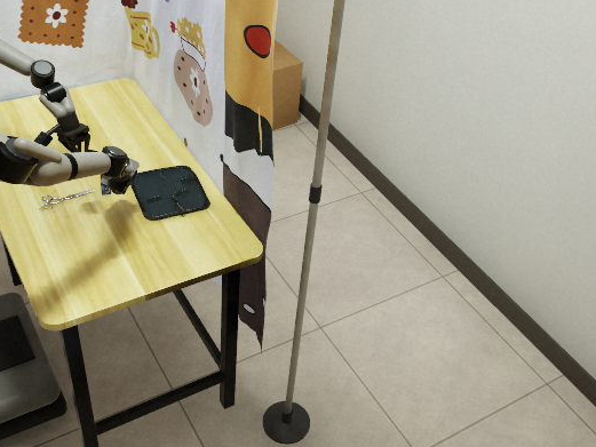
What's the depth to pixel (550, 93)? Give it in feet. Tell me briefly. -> 8 feet or so.
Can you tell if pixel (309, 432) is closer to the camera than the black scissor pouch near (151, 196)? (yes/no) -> no
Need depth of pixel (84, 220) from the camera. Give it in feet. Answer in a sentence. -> It's 7 feet away.
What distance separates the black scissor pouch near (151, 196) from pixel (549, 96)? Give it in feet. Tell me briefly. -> roughly 4 feet
